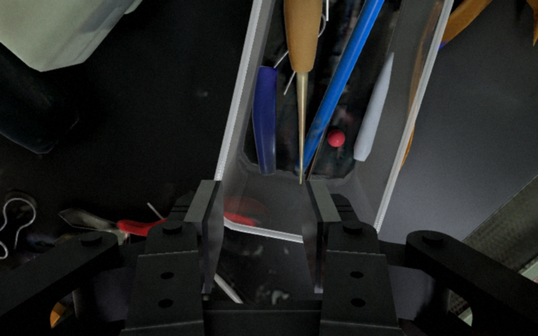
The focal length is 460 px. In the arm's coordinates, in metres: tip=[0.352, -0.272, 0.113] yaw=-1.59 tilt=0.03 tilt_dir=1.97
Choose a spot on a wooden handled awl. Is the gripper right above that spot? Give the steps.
Wooden handled awl: at (300, 21)
Spot straight below the gripper: (267, 146)
Error right in the picture ≈ 0.016 m
Error up in the picture ≈ 0.061 m
Picture right, in the arm's axes = (cos(yaw), sin(yaw)) = (cos(-1.59), sin(-1.59)) = (-0.019, -1.000)
Picture up, in the arm's axes = (-sin(yaw), cos(yaw)) = (1.000, -0.019)
Move = error right × picture right + error up × picture up = 0.016 × (-0.019, -1.000) + 0.061 × (1.000, -0.019) = (0.061, -0.017) m
Goal = tip + move = (0.352, -0.272) + (0.061, -0.017) = (0.413, -0.289) m
Length of the move = √(0.061² + (-0.017)²) = 0.063 m
Lined up (within 0.02 m)? 0.063 ≥ 0.02, so no
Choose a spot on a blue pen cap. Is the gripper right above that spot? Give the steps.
Blue pen cap: at (260, 118)
Spot straight below the gripper: (267, 146)
Error right in the picture ≈ -0.003 m
Error up in the picture ≈ 0.015 m
Picture right, in the arm's axes = (cos(yaw), sin(yaw)) = (cos(-1.59), sin(-1.59)) = (-0.019, -1.000)
Picture up, in the arm's axes = (-sin(yaw), cos(yaw)) = (1.000, -0.019)
Move = error right × picture right + error up × picture up = -0.003 × (-0.019, -1.000) + 0.015 × (1.000, -0.019) = (0.015, 0.003) m
Goal = tip + move = (0.352, -0.272) + (0.015, 0.003) = (0.367, -0.269) m
Length of the move = √(0.015² + 0.003²) = 0.015 m
Lined up (within 0.02 m)? 0.015 < 0.02, so yes
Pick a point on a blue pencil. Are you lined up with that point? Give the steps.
Blue pencil: at (354, 47)
Spot straight below the gripper: (267, 146)
Error right in the picture ≈ 0.039 m
Error up in the picture ≈ 0.050 m
Picture right, in the arm's axes = (cos(yaw), sin(yaw)) = (cos(-1.59), sin(-1.59)) = (-0.019, -1.000)
Picture up, in the arm's axes = (-sin(yaw), cos(yaw)) = (1.000, -0.019)
Move = error right × picture right + error up × picture up = 0.039 × (-0.019, -1.000) + 0.050 × (1.000, -0.019) = (0.049, -0.040) m
Goal = tip + move = (0.352, -0.272) + (0.049, -0.040) = (0.401, -0.312) m
Length of the move = √(0.049² + (-0.040)²) = 0.063 m
Lined up (within 0.02 m)? 0.063 ≥ 0.02, so no
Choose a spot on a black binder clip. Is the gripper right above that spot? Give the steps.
Black binder clip: at (12, 257)
Spot straight below the gripper: (267, 146)
Error right in the picture ≈ -0.148 m
Error up in the picture ≈ -0.070 m
Picture right, in the arm's axes = (cos(yaw), sin(yaw)) = (cos(-1.59), sin(-1.59)) = (-0.019, -1.000)
Picture up, in the arm's axes = (-sin(yaw), cos(yaw)) = (1.000, -0.019)
Move = error right × picture right + error up × picture up = -0.148 × (-0.019, -1.000) + (-0.070) × (1.000, -0.019) = (-0.067, 0.149) m
Goal = tip + move = (0.352, -0.272) + (-0.067, 0.149) = (0.285, -0.123) m
Length of the move = √((-0.067)² + 0.149²) = 0.163 m
Lined up (within 0.02 m)? 0.163 ≥ 0.02, so no
